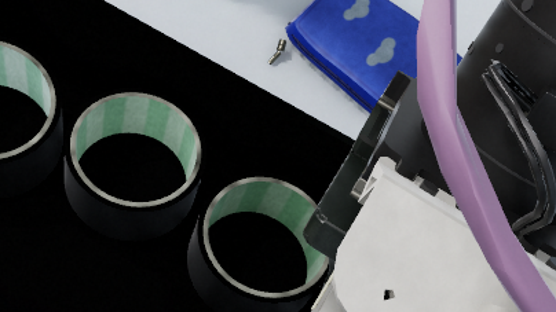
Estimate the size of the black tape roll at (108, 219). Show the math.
Actual size: about 9.8 cm
Edges: (135, 88), (135, 241)
Size in pixels = 241 - 88 = 153 px
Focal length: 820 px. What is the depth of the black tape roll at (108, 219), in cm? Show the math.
Depth = focal length * actual size / size in pixels = 820 * 9.8 / 153 = 52.5 cm
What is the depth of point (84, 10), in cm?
50.6
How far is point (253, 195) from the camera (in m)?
0.539
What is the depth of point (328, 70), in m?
0.623
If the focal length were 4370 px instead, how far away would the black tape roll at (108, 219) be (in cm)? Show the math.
Depth = focal length * actual size / size in pixels = 4370 * 9.8 / 153 = 279.9 cm
